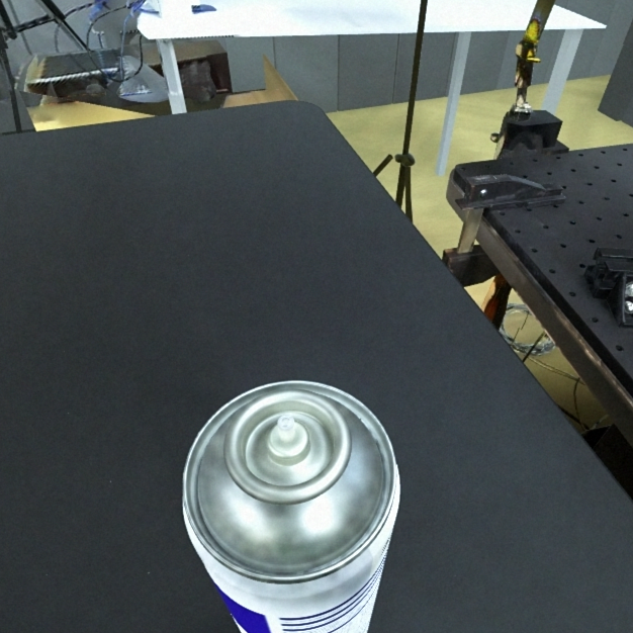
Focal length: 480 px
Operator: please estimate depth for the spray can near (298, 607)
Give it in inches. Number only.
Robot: 4.7
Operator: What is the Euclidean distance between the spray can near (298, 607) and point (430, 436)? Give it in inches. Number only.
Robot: 8.6
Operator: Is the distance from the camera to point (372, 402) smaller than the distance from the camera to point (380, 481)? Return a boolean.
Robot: False
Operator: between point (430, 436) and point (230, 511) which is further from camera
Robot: point (430, 436)
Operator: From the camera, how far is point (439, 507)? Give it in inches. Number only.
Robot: 11.4
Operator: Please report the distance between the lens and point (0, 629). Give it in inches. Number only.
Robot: 9.9
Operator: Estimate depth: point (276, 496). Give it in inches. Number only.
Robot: 4.3
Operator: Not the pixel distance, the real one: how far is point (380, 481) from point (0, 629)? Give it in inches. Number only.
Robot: 9.7
